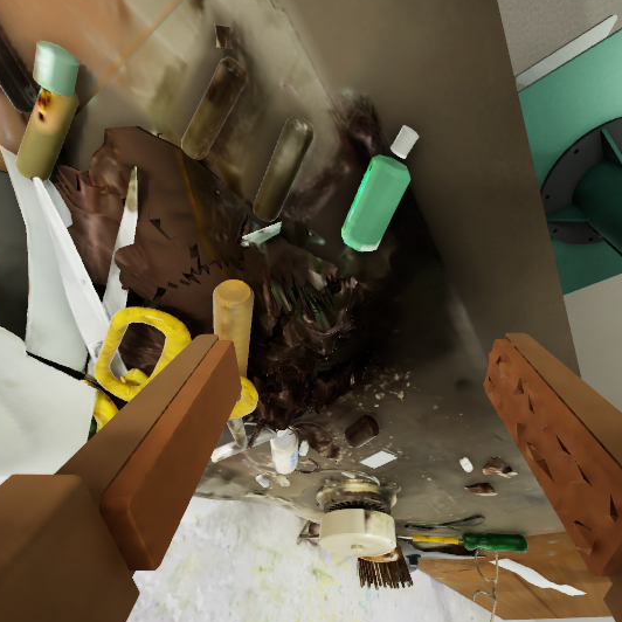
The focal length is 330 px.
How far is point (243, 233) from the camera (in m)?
0.21
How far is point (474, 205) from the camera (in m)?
0.20
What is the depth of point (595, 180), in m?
0.61
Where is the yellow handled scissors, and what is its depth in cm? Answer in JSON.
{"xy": [69, 263], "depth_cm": 18.3}
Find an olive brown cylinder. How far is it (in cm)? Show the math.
Position in the image: (205, 128)
Endpoints: (190, 157), (238, 62)
Size in the image = √((238 − 190)² + (157 − 62)²) = 106 px
Physical size ≈ 5.0 cm
Depth = focal length × physical size ÷ size in the image = 330 × 5.0 ÷ 106 = 15.6 cm
